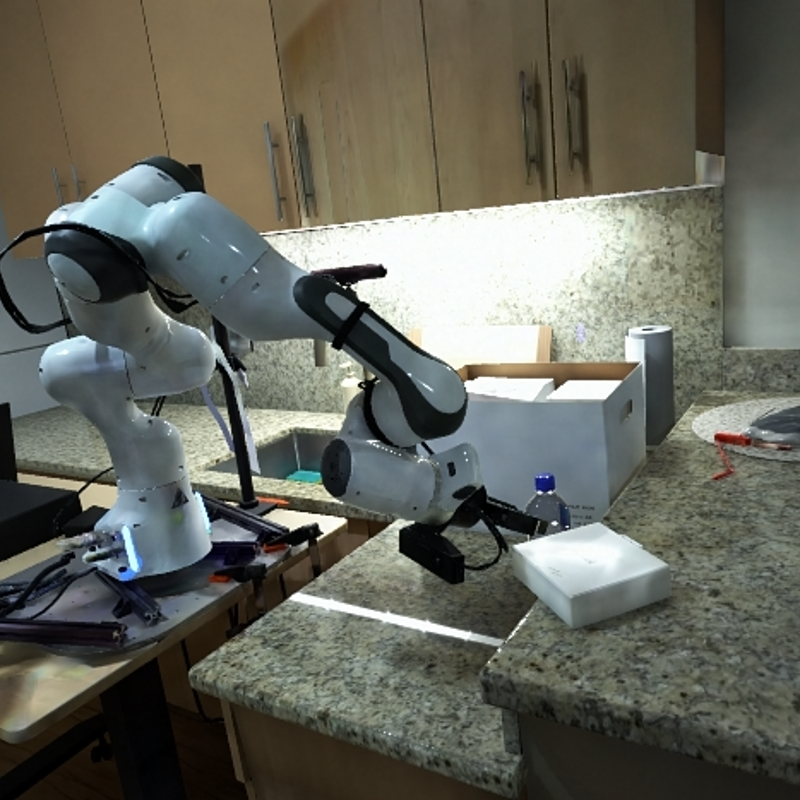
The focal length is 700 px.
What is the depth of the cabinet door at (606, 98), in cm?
136.5
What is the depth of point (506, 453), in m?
1.247
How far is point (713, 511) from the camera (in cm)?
104.6
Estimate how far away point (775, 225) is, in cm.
158.2
